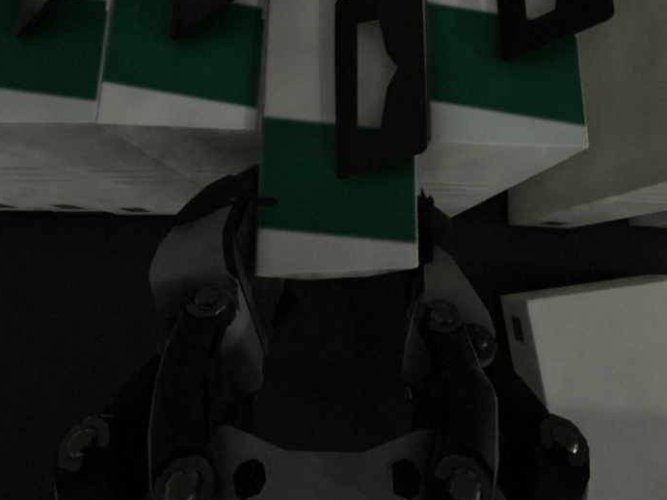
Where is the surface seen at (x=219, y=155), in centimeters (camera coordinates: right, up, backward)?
(-3.9, 3.3, -12.3)

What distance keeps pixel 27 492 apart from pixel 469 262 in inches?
12.23

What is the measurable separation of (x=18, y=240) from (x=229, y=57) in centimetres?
24.7

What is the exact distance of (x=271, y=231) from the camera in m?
0.092

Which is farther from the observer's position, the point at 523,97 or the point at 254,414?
the point at 254,414

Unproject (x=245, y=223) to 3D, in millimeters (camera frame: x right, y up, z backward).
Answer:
(-22, 7, -91)

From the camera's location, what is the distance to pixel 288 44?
0.315 feet

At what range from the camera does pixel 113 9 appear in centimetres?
10.0

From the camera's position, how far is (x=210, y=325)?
0.076 m

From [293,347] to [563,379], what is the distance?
0.513 ft

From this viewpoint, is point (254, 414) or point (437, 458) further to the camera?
point (254, 414)

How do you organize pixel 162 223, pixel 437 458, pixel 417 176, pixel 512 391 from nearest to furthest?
pixel 437 458
pixel 512 391
pixel 417 176
pixel 162 223

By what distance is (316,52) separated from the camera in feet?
0.315

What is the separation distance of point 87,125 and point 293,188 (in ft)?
0.200

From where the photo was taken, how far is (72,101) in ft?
0.324

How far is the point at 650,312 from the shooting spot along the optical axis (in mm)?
195

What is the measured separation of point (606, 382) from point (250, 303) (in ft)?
0.655

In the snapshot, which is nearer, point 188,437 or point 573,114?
point 188,437

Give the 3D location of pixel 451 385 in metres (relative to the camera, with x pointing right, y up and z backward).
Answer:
(0.022, -0.024, -0.069)

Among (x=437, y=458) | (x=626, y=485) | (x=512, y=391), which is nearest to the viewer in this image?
(x=437, y=458)

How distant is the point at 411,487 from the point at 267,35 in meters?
0.109

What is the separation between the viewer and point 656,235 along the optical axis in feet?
0.803

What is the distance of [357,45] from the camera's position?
0.093 metres
